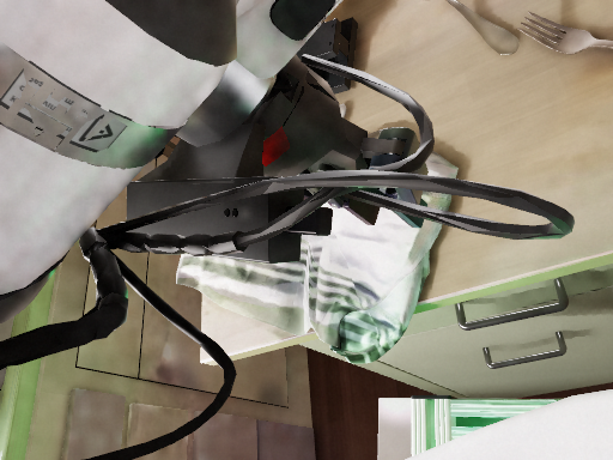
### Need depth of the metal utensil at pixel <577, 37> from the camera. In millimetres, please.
around 488mm

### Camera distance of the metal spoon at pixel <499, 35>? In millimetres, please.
around 536mm

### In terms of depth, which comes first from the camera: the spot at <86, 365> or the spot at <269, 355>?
the spot at <86, 365>

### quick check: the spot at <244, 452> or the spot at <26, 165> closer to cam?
the spot at <26, 165>

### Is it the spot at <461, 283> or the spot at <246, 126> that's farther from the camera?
the spot at <461, 283>

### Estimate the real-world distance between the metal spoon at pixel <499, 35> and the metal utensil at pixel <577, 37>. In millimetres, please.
around 75mm

